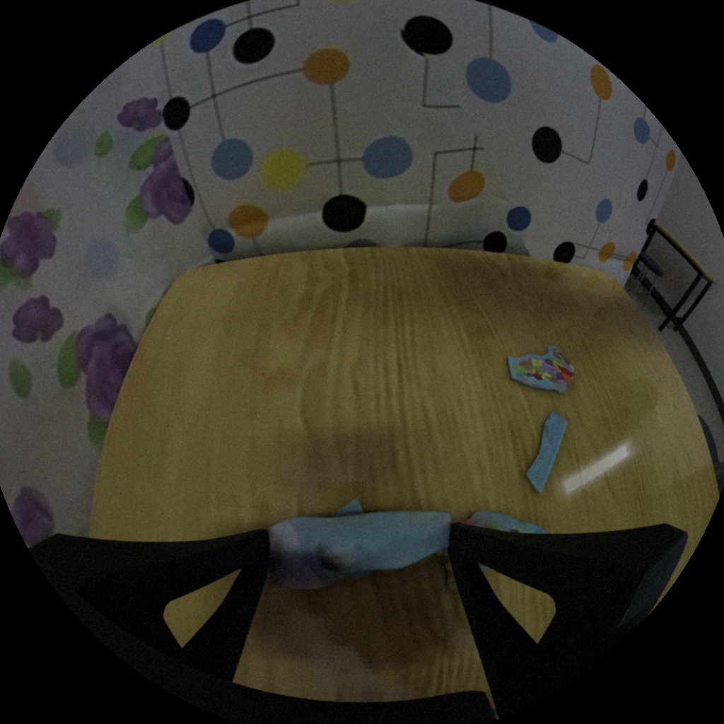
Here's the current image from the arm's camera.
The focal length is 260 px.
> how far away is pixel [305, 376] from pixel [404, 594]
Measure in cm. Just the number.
13.9
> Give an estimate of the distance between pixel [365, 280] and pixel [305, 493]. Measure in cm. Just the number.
17.4
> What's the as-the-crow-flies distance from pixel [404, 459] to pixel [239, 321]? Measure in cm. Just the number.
16.1
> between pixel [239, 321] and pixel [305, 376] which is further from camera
pixel [239, 321]
